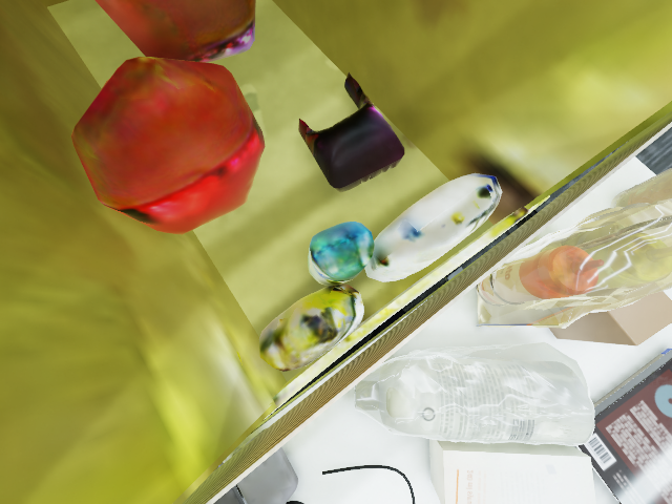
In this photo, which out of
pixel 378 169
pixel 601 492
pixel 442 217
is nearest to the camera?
pixel 442 217

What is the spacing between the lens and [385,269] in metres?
0.163

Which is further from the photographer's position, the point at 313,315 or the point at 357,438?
the point at 357,438

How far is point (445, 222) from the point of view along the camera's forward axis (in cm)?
14.4

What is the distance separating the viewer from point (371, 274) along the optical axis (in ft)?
0.593

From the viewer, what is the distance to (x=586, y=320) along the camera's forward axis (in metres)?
0.299

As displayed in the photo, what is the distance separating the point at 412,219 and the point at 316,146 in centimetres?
8.4

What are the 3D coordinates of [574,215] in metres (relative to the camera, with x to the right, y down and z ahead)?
(0.330, -0.050, 0.401)

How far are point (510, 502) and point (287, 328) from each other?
0.303 meters

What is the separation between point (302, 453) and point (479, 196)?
35.2cm

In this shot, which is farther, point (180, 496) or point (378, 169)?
point (378, 169)

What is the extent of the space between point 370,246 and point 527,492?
31.2 cm

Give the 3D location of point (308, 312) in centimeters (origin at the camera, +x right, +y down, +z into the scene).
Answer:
(-1.5, 3.2, 15.2)

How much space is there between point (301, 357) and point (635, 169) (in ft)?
1.784

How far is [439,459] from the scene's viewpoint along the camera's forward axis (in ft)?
0.987

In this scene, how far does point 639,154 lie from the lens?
1.208 metres

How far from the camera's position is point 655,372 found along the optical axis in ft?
1.087

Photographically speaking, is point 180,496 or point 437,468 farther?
point 437,468

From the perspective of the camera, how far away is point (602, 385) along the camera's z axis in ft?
1.145

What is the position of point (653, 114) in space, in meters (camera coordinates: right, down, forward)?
(0.107, -0.046, 0.098)

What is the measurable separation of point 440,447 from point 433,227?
0.268 meters

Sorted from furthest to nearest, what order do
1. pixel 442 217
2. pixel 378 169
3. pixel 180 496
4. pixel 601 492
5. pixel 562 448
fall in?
pixel 601 492
pixel 562 448
pixel 378 169
pixel 442 217
pixel 180 496

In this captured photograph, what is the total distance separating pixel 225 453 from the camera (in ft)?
0.281
